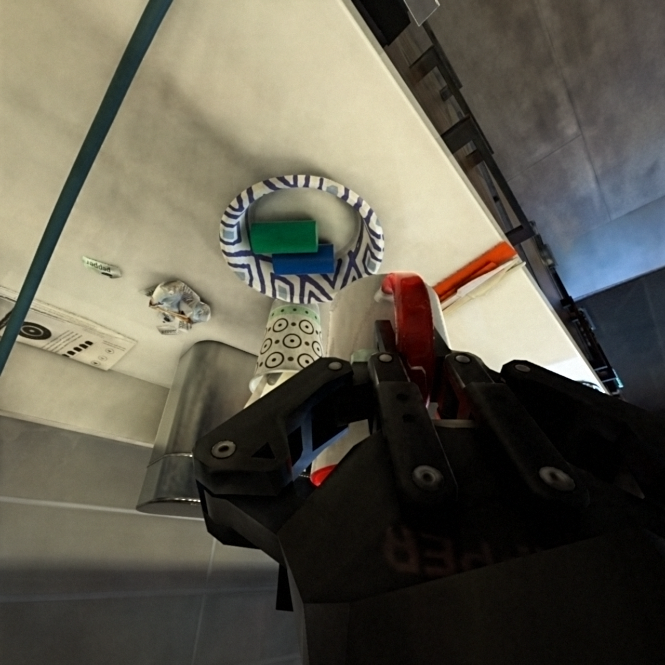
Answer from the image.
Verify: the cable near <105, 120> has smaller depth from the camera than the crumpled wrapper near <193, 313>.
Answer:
Yes.
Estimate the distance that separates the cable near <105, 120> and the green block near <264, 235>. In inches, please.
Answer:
About 5.4 inches.
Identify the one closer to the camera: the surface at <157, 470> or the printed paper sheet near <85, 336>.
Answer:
The surface at <157, 470>.
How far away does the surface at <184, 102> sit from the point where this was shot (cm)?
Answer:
About 24.9 centimeters.
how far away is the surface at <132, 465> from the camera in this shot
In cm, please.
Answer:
About 57.1 centimeters.
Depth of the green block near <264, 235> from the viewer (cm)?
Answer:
About 31.5 centimeters.
